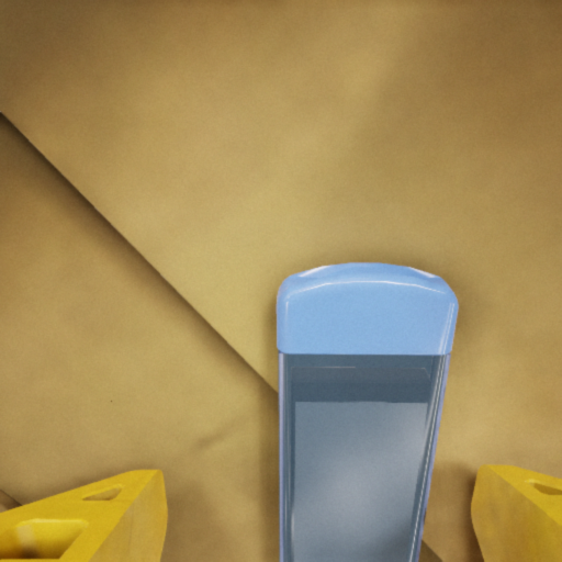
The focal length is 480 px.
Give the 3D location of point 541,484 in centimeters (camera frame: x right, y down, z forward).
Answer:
(4.5, 3.5, 8.2)

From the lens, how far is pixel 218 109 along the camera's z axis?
0.251 ft

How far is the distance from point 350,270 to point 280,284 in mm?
13

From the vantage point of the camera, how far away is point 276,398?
102mm

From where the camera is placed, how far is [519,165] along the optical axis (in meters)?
0.079

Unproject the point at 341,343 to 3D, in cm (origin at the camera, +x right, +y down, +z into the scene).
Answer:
(1.1, 1.1, 8.3)

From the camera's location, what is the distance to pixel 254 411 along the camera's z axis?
103mm

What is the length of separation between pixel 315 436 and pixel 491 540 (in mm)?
37

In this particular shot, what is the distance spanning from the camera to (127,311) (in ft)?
0.310

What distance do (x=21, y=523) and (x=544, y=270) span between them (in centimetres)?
9.5

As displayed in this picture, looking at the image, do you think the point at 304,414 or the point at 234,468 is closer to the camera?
the point at 304,414

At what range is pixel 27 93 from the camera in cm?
7.6

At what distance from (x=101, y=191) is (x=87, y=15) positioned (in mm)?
27

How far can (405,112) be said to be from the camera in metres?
0.076

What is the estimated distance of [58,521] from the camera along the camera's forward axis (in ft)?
0.231

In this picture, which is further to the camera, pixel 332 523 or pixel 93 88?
pixel 332 523
